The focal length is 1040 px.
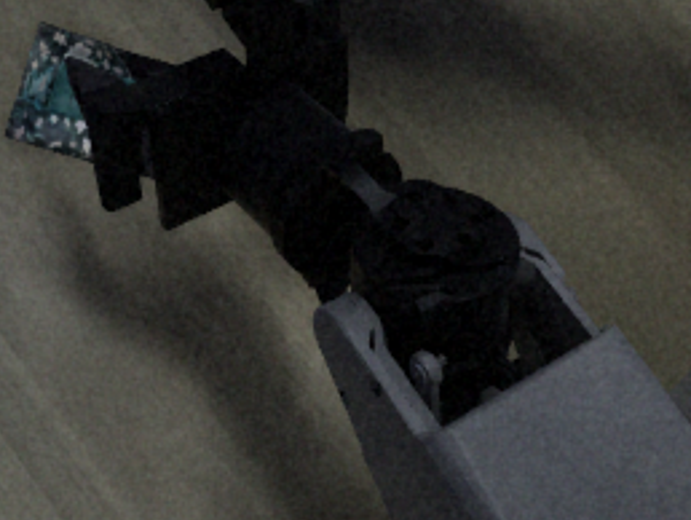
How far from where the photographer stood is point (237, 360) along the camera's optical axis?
58.6 centimetres

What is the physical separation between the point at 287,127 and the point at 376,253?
0.264 ft

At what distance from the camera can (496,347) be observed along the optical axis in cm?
40.3

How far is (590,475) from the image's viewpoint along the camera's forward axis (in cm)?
36.2

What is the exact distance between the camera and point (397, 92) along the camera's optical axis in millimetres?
688

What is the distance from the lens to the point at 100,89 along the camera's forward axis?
0.439m

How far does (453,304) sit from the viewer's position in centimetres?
36.5

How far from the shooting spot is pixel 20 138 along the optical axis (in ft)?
1.930

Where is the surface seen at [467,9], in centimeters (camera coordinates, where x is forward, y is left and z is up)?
(73.2, -8.3, 17.4)

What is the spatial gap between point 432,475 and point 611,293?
1.158ft

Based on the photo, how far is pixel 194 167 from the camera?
0.459 meters

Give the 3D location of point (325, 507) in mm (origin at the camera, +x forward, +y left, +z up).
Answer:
(573, 12, -135)

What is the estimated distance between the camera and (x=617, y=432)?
37.2 centimetres

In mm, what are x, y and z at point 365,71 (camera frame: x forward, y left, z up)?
(686, -12, 124)
